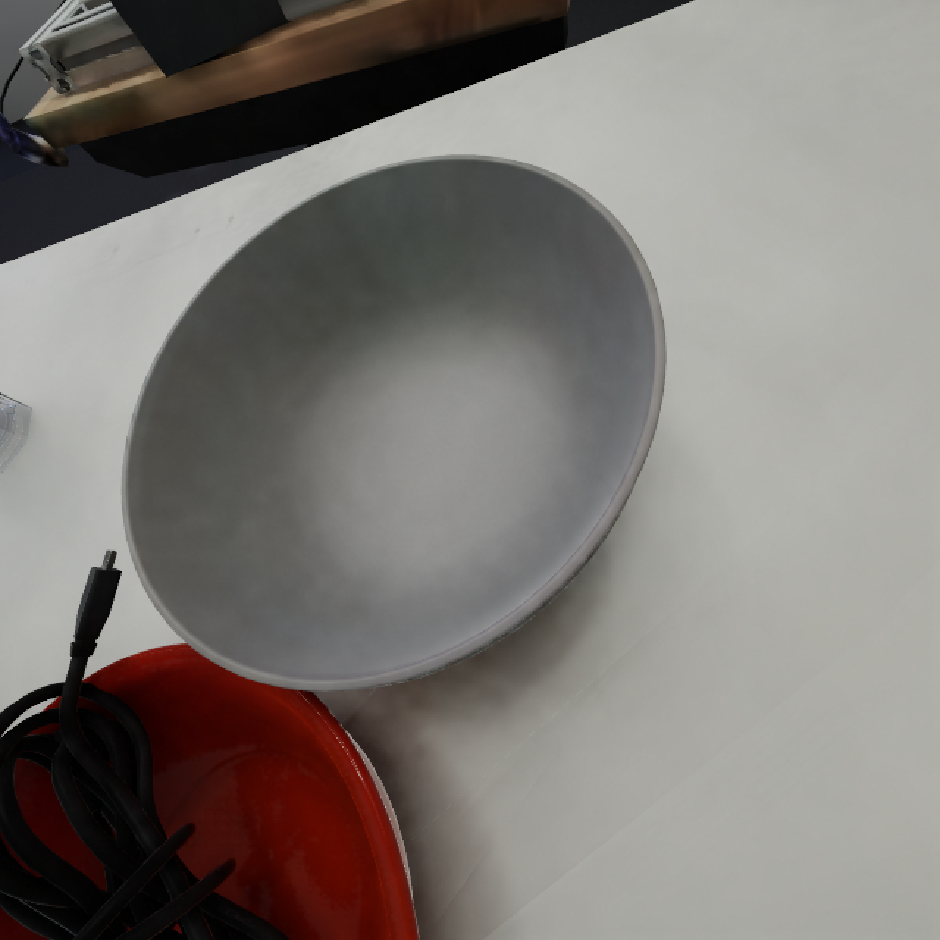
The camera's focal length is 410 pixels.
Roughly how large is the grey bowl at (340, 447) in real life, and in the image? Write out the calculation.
Real size ≈ 16.7 cm
Opposite edges: (179, 637), (607, 208)
Size in the image = √((607 - 179)² + (637 - 208)²) = 606 px
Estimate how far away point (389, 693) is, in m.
0.16
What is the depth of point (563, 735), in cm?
13.8
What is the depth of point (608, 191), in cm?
23.0
